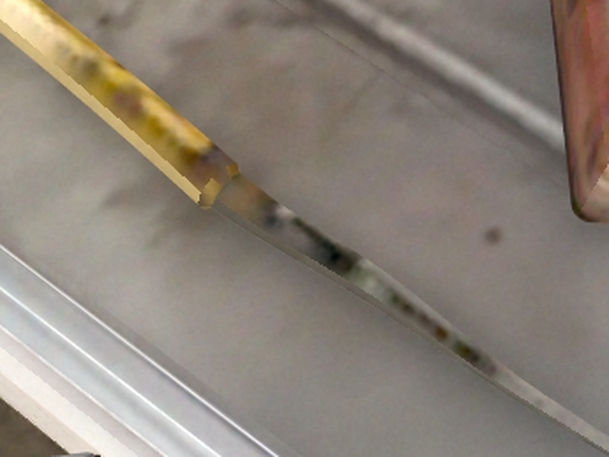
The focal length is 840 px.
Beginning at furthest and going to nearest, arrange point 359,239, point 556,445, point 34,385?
point 34,385 > point 359,239 > point 556,445

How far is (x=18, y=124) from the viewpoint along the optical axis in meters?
0.215

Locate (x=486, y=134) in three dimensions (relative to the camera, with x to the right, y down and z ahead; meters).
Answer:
(0.049, -0.025, 0.221)

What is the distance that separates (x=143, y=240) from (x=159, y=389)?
0.034m

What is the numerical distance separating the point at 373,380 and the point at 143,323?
2.05 inches

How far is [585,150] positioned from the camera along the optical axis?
0.625ft

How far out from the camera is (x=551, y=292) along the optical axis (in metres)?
0.193

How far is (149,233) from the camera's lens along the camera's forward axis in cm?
20.0

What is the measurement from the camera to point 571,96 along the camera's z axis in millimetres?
205

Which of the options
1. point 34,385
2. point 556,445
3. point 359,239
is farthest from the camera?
point 34,385

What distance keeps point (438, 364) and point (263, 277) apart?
0.145 feet

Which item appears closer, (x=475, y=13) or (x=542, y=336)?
(x=542, y=336)

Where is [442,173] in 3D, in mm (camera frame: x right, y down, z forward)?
(35, -14, 209)

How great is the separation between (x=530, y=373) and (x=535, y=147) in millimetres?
64

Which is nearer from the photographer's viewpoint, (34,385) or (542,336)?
(542,336)

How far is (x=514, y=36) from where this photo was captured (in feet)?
0.761

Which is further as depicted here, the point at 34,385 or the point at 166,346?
the point at 34,385

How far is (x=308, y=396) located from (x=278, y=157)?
6.2 centimetres

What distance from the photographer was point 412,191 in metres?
0.207

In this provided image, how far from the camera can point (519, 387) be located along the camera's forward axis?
0.176m

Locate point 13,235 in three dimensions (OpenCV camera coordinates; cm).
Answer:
(-6.7, 0.2, 20.0)

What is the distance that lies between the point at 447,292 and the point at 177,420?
0.221 feet

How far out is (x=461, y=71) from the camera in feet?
0.740
